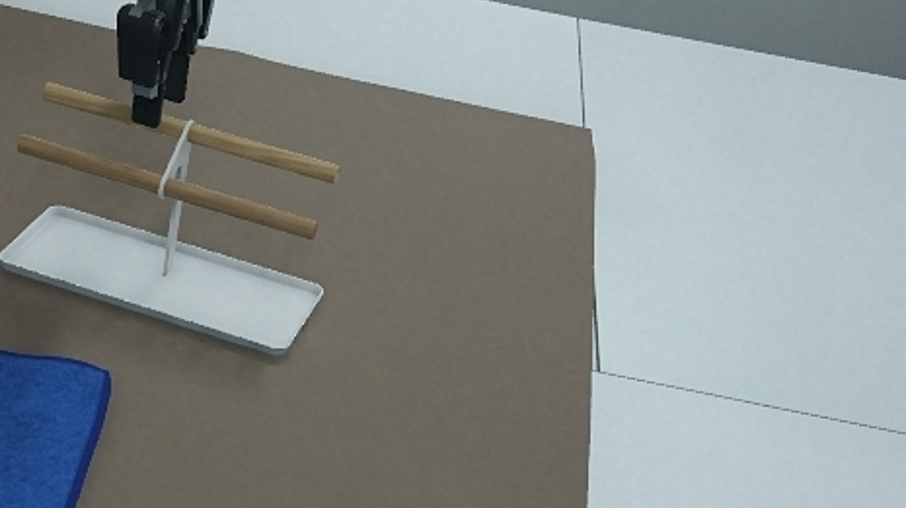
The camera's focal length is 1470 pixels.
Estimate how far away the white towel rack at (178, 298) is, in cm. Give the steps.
Real size ~ 15.0 cm
Opposite edges: (141, 312), (198, 124)
Apparent size = sqrt((198 - 141)**2 + (312 - 124)**2) = 196 px
Depth = focal length * real size / apparent size = 1470 * 15.0 / 196 = 112.5 cm
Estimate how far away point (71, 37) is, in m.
1.55
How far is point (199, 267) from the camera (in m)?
1.20
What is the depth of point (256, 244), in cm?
125.1
